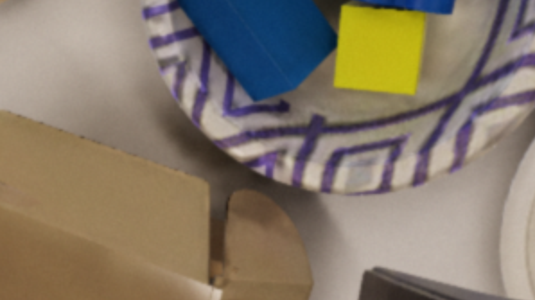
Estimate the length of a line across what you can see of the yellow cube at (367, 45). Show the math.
Physical size ≈ 3.0 cm
Opposite edges: (337, 42), (423, 53)
Size in the image = √((423 − 337)² + (53 − 42)²) = 87 px
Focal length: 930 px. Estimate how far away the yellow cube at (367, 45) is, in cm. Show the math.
Distance = focal length × physical size / size in the image = 930 × 3.0 / 87 = 32.1 cm
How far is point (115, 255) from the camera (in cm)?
36.1
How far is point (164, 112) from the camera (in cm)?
39.0
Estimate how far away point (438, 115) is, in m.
0.34
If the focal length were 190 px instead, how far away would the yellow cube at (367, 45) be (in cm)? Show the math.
Distance = focal length × physical size / size in the image = 190 × 3.0 / 87 = 6.6 cm
